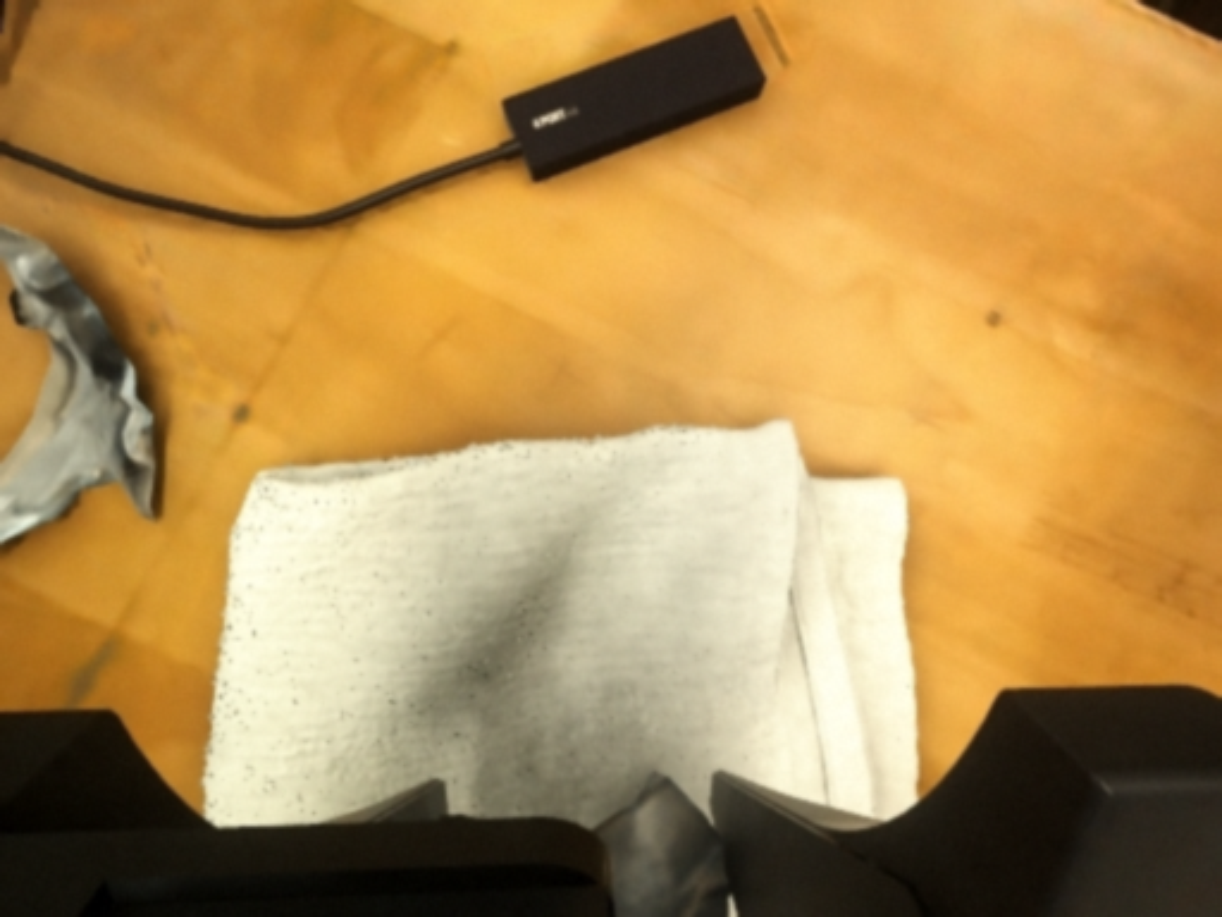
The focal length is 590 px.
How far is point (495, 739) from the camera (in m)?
0.18
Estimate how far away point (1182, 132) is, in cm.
23.2
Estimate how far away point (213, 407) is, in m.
0.20
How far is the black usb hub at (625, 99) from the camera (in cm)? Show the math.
Physical span ≈ 9.1 cm
Opposite edges: (520, 140), (754, 51)
Apparent span = √((754 − 520)² + (140 − 51)²) = 250 px
Distance = focal length × physical span / apparent span = 590 × 9.1 / 250 = 21.5 cm
